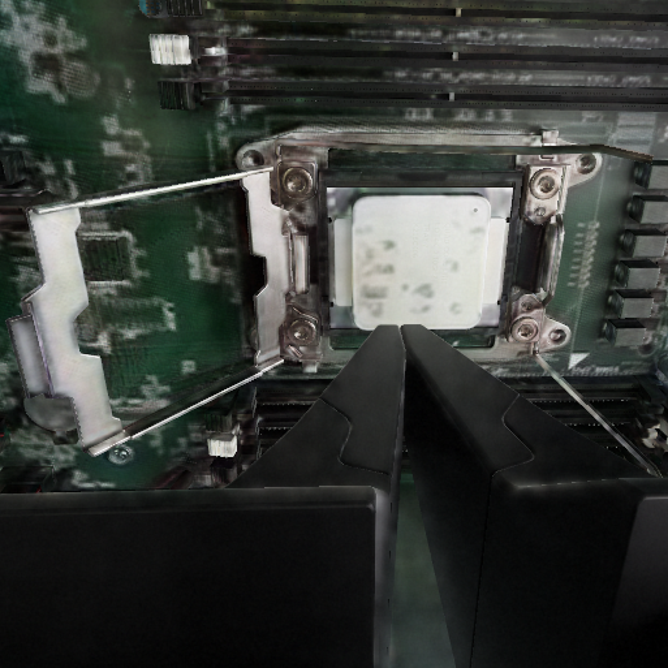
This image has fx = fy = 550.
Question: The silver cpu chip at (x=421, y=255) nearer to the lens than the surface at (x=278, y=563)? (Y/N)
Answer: N

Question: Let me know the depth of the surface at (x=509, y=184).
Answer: Roughly 151 mm.

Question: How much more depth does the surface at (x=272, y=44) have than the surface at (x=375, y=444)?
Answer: The gap is 70 mm.

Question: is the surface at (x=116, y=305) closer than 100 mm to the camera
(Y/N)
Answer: N

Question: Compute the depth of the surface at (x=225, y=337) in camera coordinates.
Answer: Its depth is about 181 mm.

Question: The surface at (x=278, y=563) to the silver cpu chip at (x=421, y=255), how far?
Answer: About 129 mm apart.

